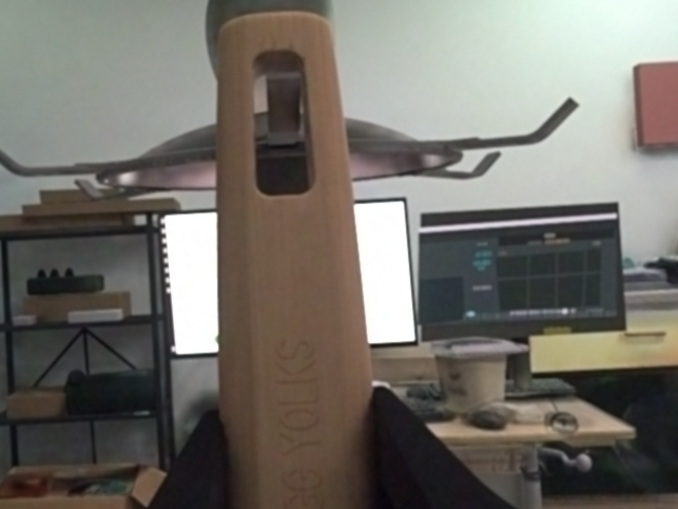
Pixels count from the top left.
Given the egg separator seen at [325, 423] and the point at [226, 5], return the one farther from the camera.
The point at [226, 5].
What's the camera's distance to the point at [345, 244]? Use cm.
Approximately 10.6 centimetres.
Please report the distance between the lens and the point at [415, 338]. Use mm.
Approximately 1781 millimetres.
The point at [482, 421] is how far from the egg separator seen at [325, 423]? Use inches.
Approximately 59.7 inches.
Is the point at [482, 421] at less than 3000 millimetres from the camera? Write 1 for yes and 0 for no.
1
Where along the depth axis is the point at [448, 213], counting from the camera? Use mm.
Approximately 1921 millimetres.
